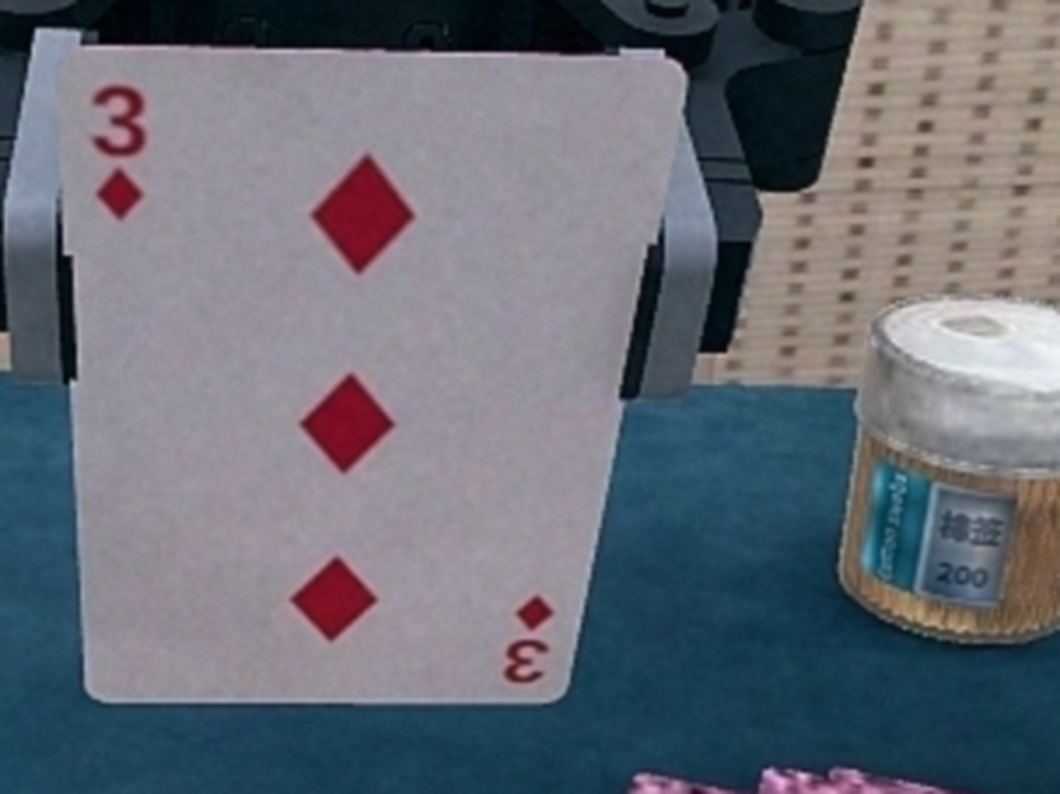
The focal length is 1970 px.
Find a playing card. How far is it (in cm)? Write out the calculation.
Location: (306, 281)
Endpoints: (76, 374), (621, 374)
Apparent size = 621 − 76 = 545 px
Real size ≈ 5.5 cm
Distance = focal length × real size / apparent size = 1970 × 5.5 / 545 = 19.9 cm
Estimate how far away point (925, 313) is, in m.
0.571
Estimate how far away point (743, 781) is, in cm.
50.1
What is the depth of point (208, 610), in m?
0.223
